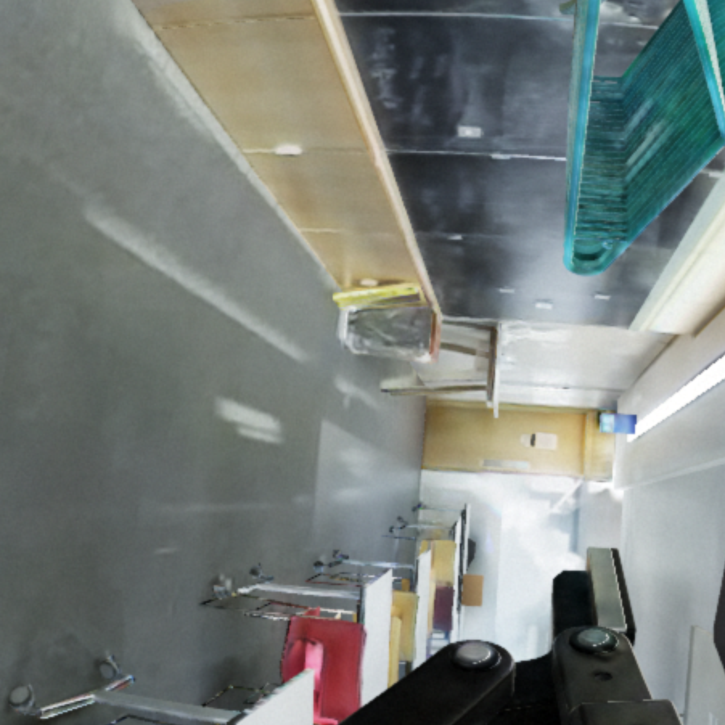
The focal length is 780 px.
Tell me the distance from the viewpoint to the spot at pixel <547, 667>. (in cm)
Answer:
The camera's distance to the spot at pixel <547, 667> comes out to 11.1 cm.
Depth reading at the spot at pixel <659, 68> in cm?
Answer:
Looking through the camera, the spot at pixel <659, 68> is about 70.5 cm away.
What is the depth value of the spot at pixel <582, 261> in cm?
Answer:
The distance from the camera to the spot at pixel <582, 261> is 75.6 cm.
How far does the camera sit from the spot at pixel <618, 164> in cm?
Answer:
The camera sees the spot at pixel <618, 164> at a depth of 74.1 cm.
Could you figure out which of the spot at pixel <629, 714> and the spot at pixel <677, 184> is farther away?
Answer:
Comparing how far the spot at pixel <629, 714> and the spot at pixel <677, 184> are from the camera, the farther is the spot at pixel <677, 184>.
